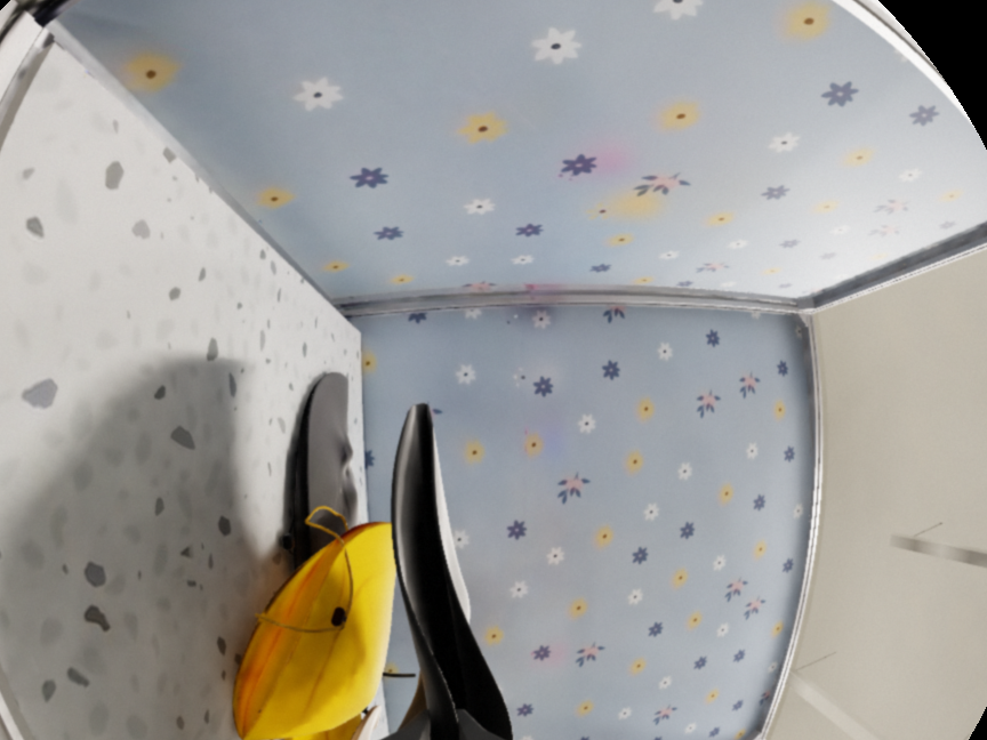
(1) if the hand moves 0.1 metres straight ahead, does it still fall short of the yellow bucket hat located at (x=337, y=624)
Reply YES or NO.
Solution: YES
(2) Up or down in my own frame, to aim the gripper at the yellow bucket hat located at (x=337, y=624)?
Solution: down
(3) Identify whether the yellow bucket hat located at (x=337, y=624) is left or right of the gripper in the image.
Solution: left
